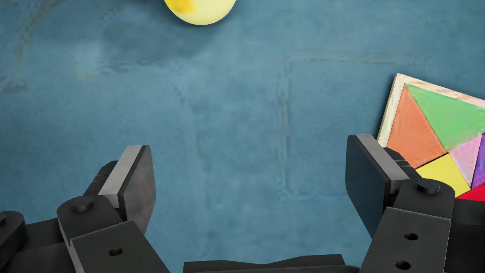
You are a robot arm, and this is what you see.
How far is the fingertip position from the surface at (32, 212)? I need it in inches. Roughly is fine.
About 12 inches.
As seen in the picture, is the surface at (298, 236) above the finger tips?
No.
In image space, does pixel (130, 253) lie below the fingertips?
Yes.
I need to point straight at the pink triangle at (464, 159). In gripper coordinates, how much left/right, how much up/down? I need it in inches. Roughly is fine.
Right: 8 inches; down: 4 inches.
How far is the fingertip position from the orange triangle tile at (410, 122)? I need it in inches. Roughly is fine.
About 11 inches.
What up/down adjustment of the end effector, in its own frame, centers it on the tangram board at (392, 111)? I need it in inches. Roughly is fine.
Down: 2 inches.
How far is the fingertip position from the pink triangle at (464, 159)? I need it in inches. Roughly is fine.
About 12 inches.
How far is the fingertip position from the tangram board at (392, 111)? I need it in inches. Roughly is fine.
About 11 inches.
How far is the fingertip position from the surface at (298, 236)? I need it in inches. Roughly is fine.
About 9 inches.
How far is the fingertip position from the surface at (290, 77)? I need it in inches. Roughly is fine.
About 11 inches.
